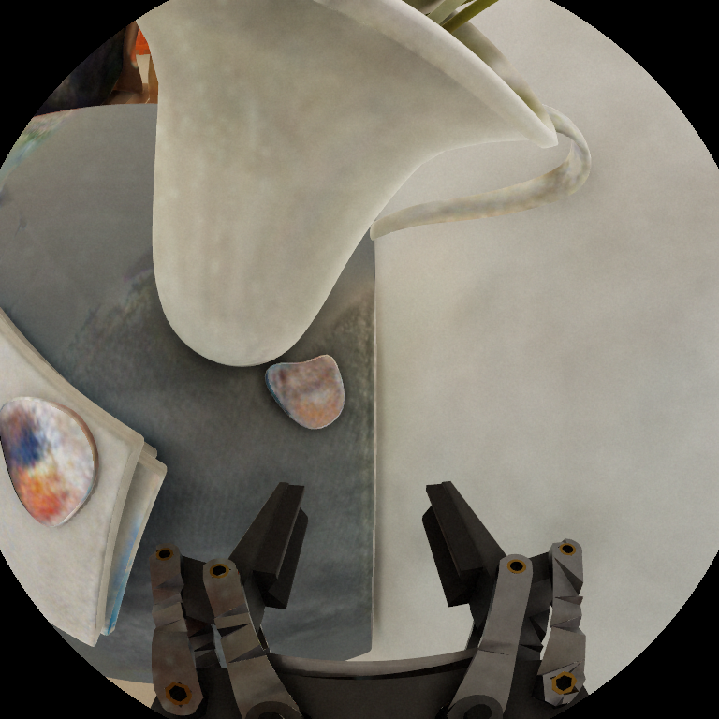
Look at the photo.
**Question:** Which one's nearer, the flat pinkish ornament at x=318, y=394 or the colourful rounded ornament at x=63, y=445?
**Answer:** The colourful rounded ornament is nearer the lens.

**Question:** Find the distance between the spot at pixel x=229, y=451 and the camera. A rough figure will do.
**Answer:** Roughly 18cm.

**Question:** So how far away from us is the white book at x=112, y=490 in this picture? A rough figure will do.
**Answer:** The camera is 8cm from the white book at x=112, y=490.

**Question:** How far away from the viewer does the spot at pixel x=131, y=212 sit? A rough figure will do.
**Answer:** Somewhere near 15cm.

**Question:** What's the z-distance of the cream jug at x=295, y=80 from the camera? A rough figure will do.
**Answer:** 2cm or so.

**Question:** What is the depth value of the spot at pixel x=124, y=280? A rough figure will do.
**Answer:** Depth: 15cm.

